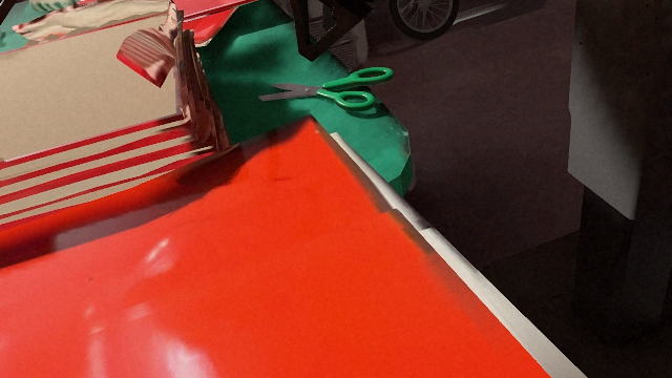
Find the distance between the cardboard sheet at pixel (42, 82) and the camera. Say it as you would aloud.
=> Forty-two centimetres.
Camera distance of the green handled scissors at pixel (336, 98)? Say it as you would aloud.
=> Forty-seven centimetres.
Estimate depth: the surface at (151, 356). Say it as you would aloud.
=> Twenty-two centimetres.
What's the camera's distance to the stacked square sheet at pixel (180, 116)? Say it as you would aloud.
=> Thirty-three centimetres.
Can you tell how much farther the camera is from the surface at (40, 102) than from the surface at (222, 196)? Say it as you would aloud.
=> Eight centimetres.
